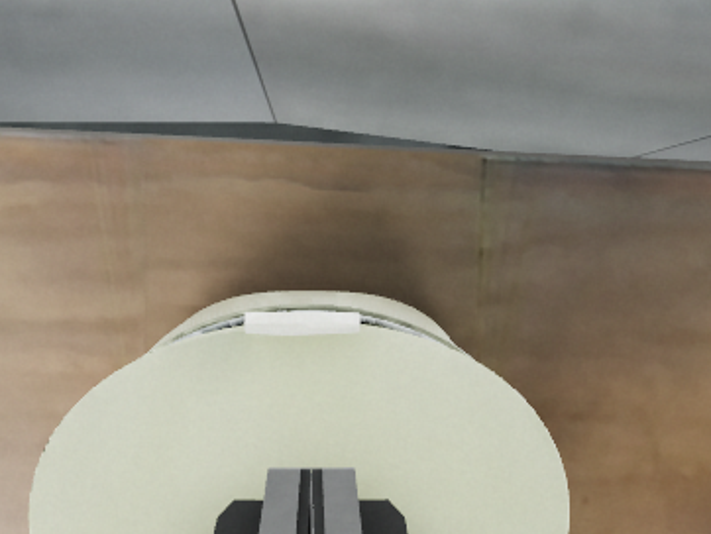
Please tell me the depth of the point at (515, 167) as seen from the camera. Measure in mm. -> about 385 mm
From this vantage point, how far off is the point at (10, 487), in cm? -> about 38.0 cm
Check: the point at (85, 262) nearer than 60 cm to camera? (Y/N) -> Y
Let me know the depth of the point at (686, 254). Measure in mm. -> about 389 mm
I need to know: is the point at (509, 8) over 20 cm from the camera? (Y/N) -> Y
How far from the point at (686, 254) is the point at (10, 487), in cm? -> about 29.3 cm
